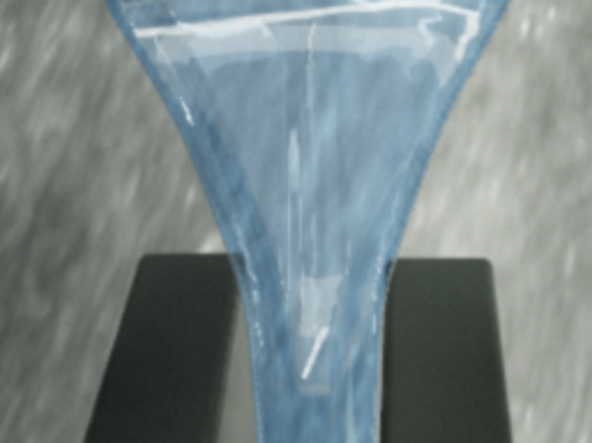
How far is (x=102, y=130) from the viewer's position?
13.10 inches

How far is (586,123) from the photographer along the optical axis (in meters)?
0.329

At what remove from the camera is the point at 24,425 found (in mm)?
306

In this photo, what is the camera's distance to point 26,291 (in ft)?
1.042

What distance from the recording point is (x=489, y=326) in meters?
0.090

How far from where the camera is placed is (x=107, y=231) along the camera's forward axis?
0.323 metres

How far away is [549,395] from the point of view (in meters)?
0.304
